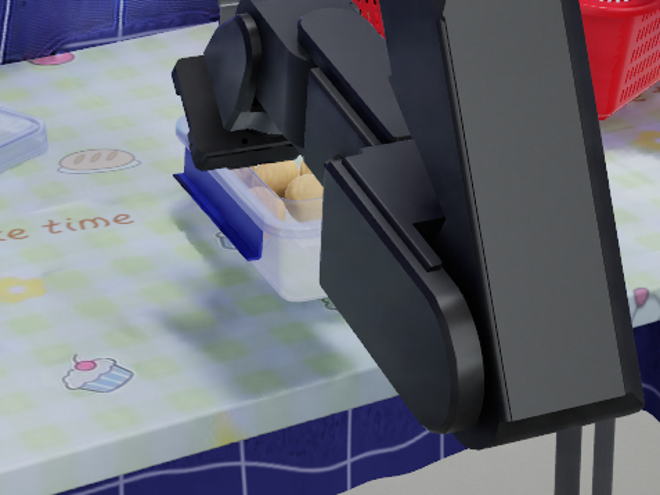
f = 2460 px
- the point at [616, 53] distance from lens: 1.81 m
- the point at [534, 155] observed depth: 1.17 m
- Euclidean distance the point at [162, 450] to the point at [534, 155]: 0.37 m
- viewer distance to the point at [598, 174]: 1.19 m
- the point at [86, 144] camera distance: 1.82 m
- Euclidean the point at [616, 53]–the point at [90, 362]: 0.52 m
- the point at [162, 450] depth value: 1.44 m
